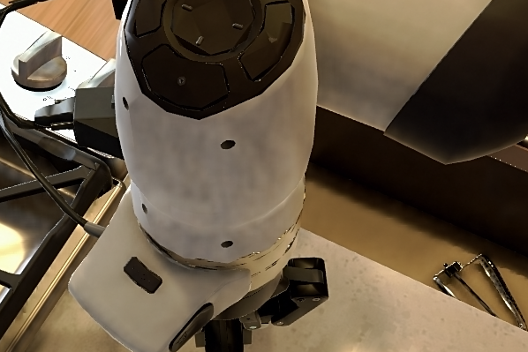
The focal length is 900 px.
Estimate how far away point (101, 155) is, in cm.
76.5
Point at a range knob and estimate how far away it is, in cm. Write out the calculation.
Location: (37, 64)
Opposite edges: (18, 86), (62, 50)
Size in the image = sqrt((62 - 18)**2 + (86 - 50)**2) = 57 px
Real size ~ 5.5 cm
Distance from the camera = focal length * real size / size in the image = 900 * 5.5 / 57 = 86.8 cm
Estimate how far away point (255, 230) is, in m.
0.420
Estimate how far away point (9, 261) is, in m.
0.797
